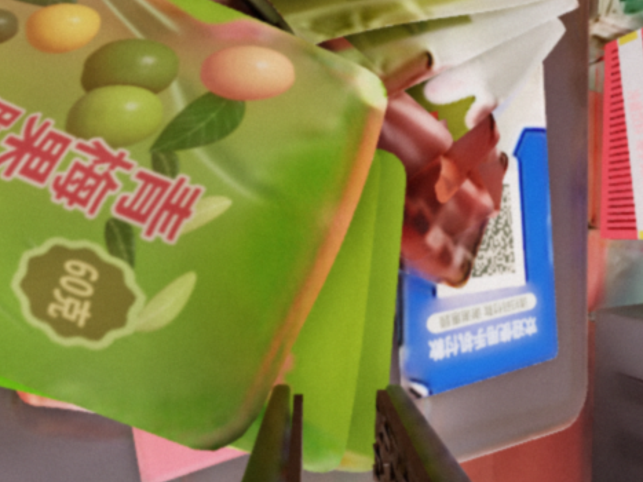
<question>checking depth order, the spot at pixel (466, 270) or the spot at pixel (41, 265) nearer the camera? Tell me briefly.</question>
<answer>The spot at pixel (41, 265), I think.</answer>
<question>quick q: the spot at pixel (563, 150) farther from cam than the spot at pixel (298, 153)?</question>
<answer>Yes.</answer>
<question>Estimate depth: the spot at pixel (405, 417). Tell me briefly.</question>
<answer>Maybe 65 mm.</answer>
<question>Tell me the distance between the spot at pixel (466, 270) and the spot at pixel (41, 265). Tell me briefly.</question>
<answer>About 175 mm.</answer>
